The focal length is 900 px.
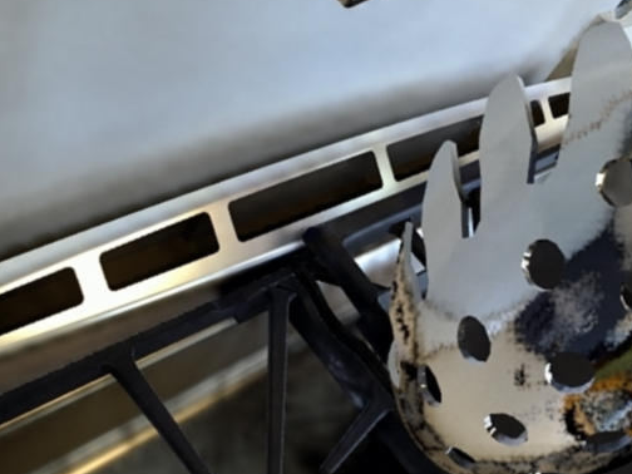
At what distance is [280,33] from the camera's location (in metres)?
0.541

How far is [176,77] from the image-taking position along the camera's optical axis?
51.0cm

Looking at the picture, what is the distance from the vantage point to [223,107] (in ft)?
1.871

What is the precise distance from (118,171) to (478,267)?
455 mm

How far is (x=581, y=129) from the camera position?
11.5 centimetres

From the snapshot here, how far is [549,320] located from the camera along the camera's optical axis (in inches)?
4.48

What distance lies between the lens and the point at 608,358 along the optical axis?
112 mm

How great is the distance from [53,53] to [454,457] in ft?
1.132

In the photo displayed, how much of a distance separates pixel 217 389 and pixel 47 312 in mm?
129

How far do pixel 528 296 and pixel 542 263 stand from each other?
0.559m

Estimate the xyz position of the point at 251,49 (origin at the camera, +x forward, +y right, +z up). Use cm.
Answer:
(53.6, -3.8, 11.1)

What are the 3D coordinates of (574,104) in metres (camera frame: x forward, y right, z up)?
(0.118, 0.035, 0.018)

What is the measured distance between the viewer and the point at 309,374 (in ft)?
2.070

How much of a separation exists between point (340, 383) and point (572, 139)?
46.3cm

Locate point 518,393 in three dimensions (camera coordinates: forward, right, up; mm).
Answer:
(120, 27, -21)

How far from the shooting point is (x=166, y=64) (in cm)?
49.4

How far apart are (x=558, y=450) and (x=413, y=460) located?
0.431m

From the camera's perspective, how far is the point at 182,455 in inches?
18.60
